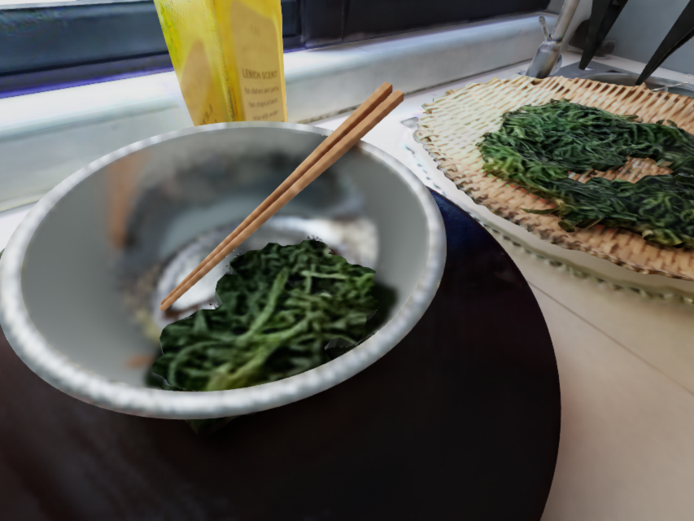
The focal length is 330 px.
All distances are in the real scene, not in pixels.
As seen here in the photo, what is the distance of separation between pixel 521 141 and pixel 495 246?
0.29 metres

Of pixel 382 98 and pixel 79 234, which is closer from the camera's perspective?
pixel 79 234

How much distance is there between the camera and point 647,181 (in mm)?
406

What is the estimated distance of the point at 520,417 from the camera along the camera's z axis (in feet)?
0.57

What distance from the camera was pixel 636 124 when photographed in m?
0.51

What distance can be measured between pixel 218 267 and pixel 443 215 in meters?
0.19

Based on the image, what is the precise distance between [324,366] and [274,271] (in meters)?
0.11

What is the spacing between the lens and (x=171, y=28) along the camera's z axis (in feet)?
0.97

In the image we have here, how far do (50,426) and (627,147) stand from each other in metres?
0.67

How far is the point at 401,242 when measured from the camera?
0.698 ft

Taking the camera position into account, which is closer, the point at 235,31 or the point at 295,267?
the point at 295,267

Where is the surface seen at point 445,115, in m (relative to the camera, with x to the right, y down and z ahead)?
(0.151, -0.223, 0.513)

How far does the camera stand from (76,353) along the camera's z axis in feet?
0.44

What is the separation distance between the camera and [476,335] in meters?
0.21

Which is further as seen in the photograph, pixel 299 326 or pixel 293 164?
pixel 293 164

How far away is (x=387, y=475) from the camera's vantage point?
15.2 centimetres

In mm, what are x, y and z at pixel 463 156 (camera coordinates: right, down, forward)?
(151, -135, 436)
